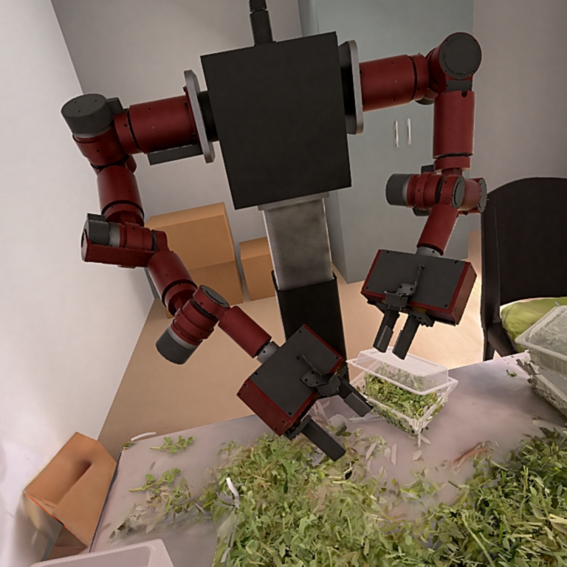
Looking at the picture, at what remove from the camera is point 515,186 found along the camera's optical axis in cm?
134.3

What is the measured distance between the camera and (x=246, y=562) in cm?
40.9

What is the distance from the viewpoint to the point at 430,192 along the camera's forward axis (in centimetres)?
64.1

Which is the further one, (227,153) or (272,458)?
(227,153)

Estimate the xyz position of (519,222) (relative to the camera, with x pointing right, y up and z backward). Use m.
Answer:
(0.827, 0.214, -1.370)

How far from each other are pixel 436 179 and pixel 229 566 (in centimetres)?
60.3

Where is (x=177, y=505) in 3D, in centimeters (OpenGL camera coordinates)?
(-13.6, -28.4, -50.1)

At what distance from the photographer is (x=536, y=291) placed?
1.420m

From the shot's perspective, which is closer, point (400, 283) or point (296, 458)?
point (296, 458)

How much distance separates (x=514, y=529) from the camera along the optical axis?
15.49 inches

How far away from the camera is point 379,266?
0.638m

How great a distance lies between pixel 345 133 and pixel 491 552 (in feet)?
2.548

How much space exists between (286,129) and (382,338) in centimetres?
51.6

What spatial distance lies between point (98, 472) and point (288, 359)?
133.3cm

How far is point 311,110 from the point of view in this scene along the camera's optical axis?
84.5cm

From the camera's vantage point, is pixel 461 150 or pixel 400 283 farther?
pixel 461 150

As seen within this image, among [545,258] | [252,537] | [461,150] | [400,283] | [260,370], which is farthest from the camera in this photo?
[545,258]

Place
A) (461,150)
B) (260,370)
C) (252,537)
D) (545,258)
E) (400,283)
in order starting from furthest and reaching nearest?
(545,258) → (461,150) → (400,283) → (260,370) → (252,537)

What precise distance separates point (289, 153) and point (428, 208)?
0.351 metres

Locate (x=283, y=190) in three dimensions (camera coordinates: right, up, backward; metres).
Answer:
(0.001, 0.215, -0.906)

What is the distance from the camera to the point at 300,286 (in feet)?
3.359

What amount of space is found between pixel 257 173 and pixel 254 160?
0.097 ft

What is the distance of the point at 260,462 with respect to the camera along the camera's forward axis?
1.801 feet
